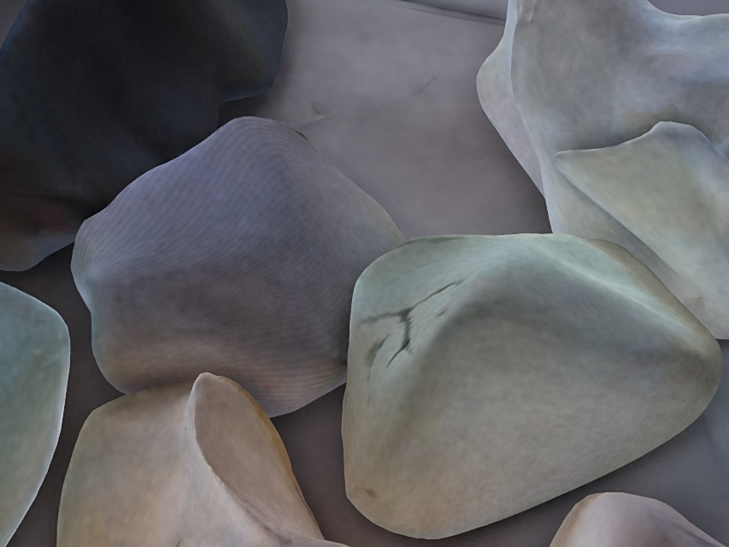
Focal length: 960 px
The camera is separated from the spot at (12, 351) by 17.3 cm.
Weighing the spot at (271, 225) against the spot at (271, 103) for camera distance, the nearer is the spot at (271, 225).
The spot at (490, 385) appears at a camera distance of 16.9 cm.
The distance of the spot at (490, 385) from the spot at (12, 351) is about 8.6 cm.
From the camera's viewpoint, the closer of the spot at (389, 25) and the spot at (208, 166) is the spot at (208, 166).
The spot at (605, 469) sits 20.4 cm from the camera.
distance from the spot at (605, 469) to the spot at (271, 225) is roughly 8.7 cm
